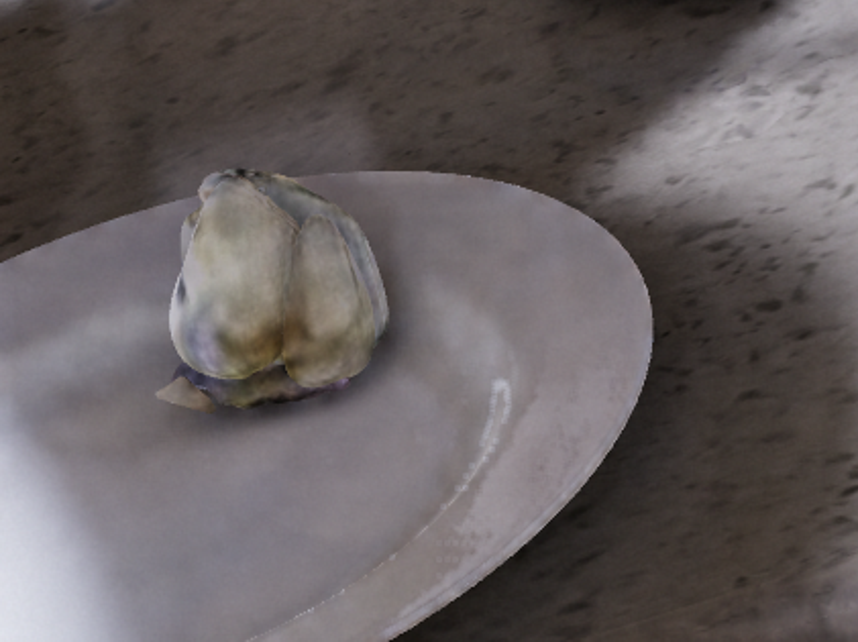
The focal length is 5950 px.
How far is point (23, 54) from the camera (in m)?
1.49
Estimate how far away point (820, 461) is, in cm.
120.9
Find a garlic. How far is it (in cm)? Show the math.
Position in the image: (251, 318)
Edges: (264, 403), (299, 185)
Apparent size = sqrt((299 - 264)^2 + (403 - 185)^2) = 221 px
Actual size: about 4.7 cm
Distance from the camera = focal length * actual size / apparent size = 5950 * 4.7 / 221 = 126.5 cm
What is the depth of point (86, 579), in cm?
123.9
